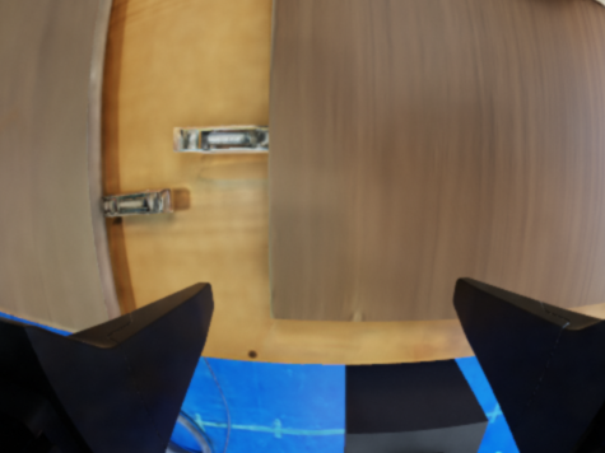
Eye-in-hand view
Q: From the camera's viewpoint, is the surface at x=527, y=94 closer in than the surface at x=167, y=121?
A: yes
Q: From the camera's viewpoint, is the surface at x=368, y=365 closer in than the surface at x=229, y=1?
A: no
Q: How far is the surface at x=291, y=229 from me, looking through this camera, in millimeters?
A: roughly 190 millimetres
